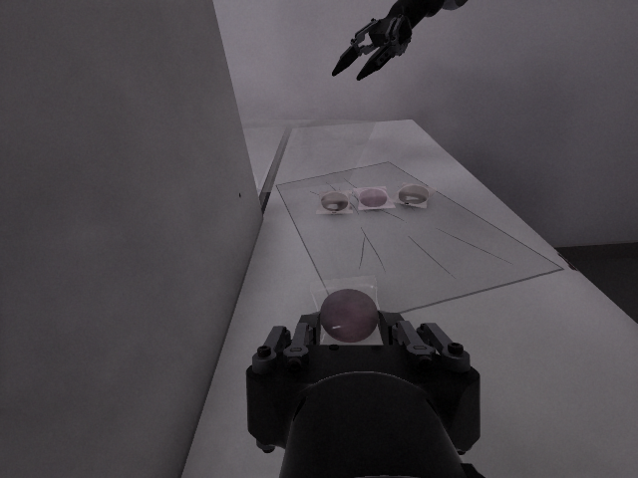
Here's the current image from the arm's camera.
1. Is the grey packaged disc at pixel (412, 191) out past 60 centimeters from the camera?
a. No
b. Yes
a
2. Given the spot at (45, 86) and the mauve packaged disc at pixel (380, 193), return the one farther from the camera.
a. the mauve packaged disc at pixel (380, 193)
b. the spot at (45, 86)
a
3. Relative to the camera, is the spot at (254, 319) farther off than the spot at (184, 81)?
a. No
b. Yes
b
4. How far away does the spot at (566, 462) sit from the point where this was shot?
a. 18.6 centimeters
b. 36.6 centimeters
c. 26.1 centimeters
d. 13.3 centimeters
a
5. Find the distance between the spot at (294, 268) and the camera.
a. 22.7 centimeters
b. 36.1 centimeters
b
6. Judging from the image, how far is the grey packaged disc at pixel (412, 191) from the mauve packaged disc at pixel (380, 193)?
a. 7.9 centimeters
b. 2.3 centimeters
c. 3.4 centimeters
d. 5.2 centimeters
d
